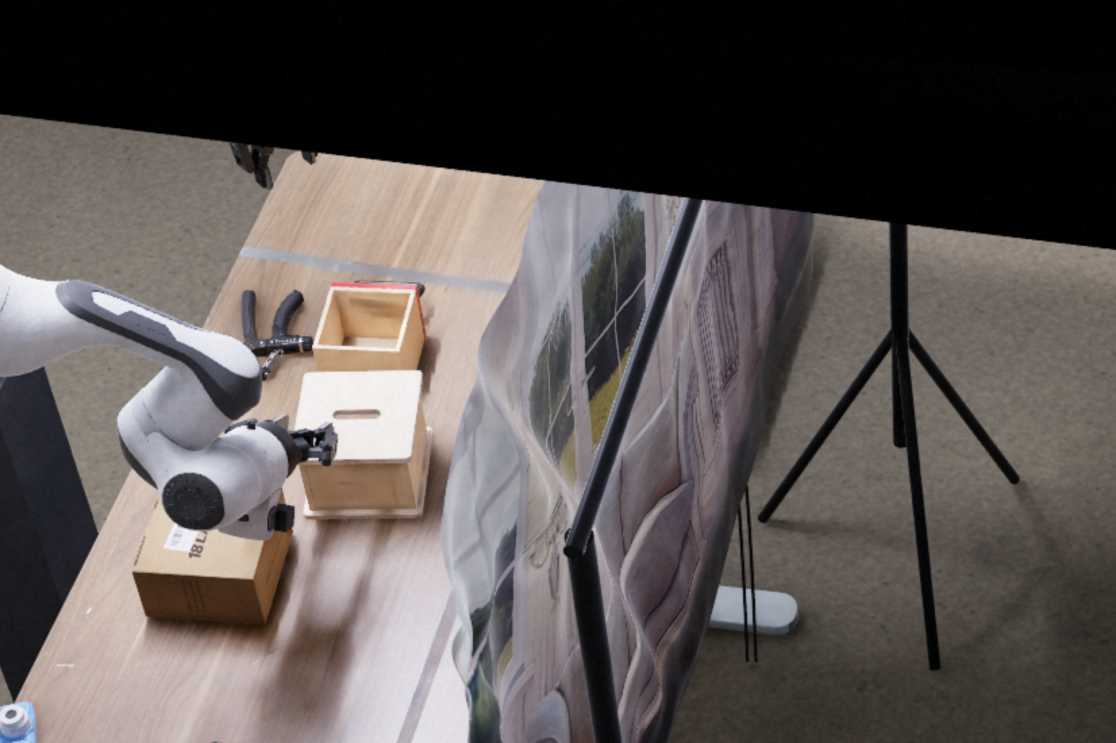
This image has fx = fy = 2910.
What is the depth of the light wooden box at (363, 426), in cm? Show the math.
Real span ≈ 18.4 cm
Opposite edges: (362, 371), (365, 518)
Span in pixels = √((365 - 362)² + (518 - 371)²) = 147 px
Depth = focal length · real span / span in pixels = 2910 · 18.4 / 147 = 364.2 cm
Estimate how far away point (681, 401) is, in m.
3.372
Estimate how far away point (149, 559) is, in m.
3.485
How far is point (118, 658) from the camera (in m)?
3.499
